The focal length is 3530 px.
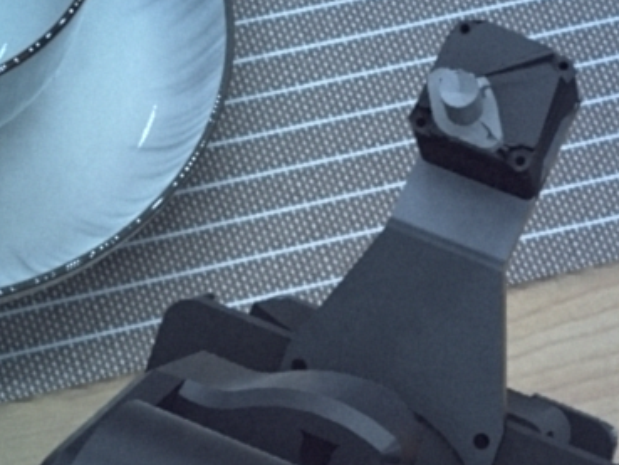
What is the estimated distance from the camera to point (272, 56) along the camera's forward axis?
3.298 ft

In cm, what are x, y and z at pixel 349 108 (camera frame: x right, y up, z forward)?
(1.1, 3.5, 99.7)

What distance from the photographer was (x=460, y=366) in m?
0.695

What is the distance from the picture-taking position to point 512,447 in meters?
0.697

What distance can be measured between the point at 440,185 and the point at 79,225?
0.903 feet

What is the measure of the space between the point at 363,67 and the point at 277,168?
4.3 cm

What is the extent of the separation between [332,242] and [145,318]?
5.7 centimetres

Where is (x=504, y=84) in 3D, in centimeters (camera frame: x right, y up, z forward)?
(3.8, 2.8, 68.1)

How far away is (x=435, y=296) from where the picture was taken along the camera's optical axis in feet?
2.282

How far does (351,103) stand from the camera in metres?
0.998

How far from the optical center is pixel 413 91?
1002 millimetres

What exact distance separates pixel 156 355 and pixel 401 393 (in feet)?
0.174

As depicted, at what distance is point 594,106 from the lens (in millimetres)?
1003

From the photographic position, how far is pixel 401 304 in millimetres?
698

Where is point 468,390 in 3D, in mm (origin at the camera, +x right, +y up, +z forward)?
(31, -31, 695)

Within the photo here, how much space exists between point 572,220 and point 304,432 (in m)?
0.335

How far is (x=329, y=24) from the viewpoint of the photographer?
1.012 metres

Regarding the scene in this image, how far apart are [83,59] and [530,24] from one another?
5.13 inches
